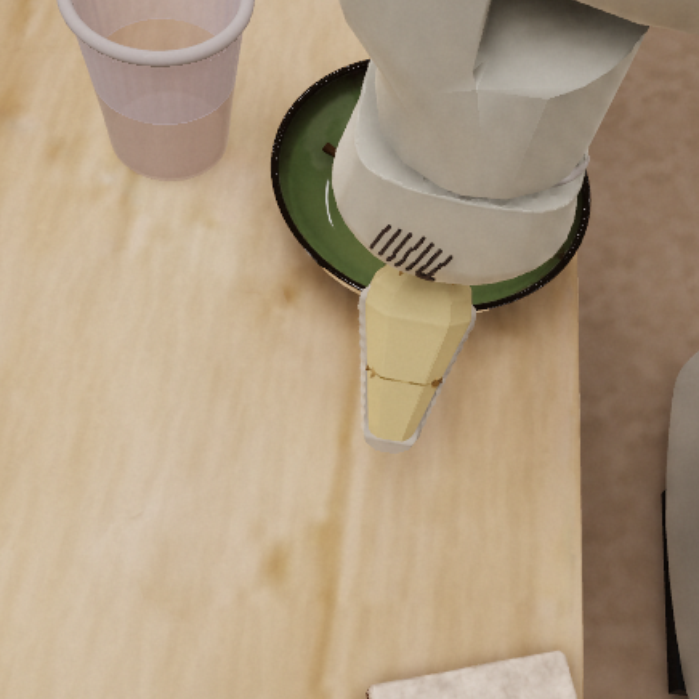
Operator: Depth-wise, the translucent plastic cup at (165, 80) or the spot at (672, 143): which comes first? Tell me briefly.
Robot: Pretty sure it's the translucent plastic cup at (165, 80).
Operator: Can you tell how far the spot at (582, 246) is from the camera? Measure in cm. Tell me briefly.
Robot: The spot at (582, 246) sits about 118.3 cm away.
Operator: how far away is the spot at (593, 476) from the translucent plastic cup at (165, 80)
Measure in cm. Tell me briefly.
Robot: That's roughly 68.5 cm.
Operator: How far off is the spot at (691, 610) from whoever took this picture? Measure in cm. Tell me briefly.
Robot: 89.2 cm or so.
